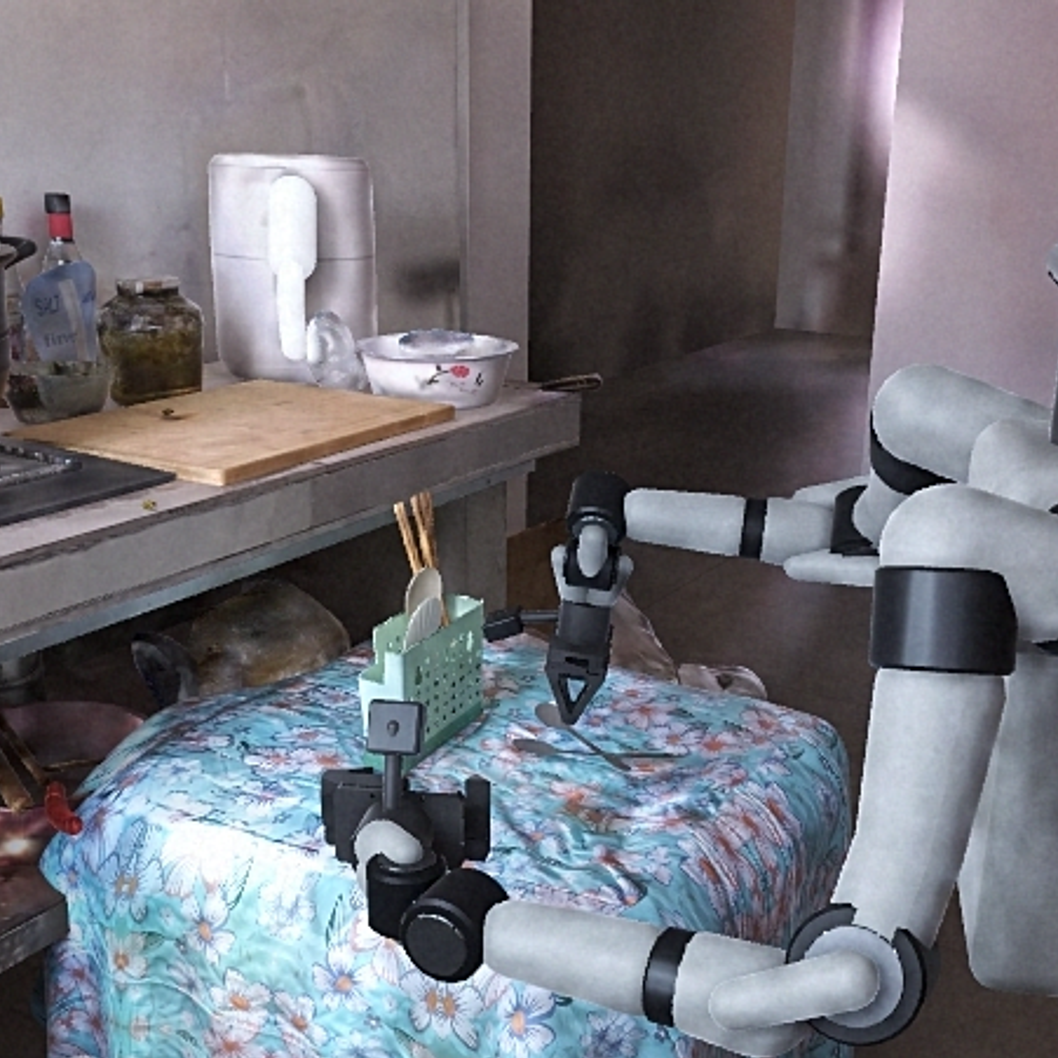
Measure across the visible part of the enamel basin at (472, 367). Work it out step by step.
Physical span ≈ 19.7 cm
Opposite edges: (361, 355), (504, 378)
Span in pixels = √((504 − 361)² + (378 − 355)²) = 145 px
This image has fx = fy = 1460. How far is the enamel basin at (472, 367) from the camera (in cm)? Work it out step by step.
Distance = focal length × physical span ÷ span in pixels = 1460 × 19.7 ÷ 145 = 198.4 cm
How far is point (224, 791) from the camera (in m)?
1.539
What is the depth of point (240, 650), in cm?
188.8
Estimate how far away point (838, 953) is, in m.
0.876
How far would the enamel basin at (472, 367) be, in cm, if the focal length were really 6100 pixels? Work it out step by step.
Distance = focal length × physical span ÷ span in pixels = 6100 × 19.7 ÷ 145 = 828.8 cm
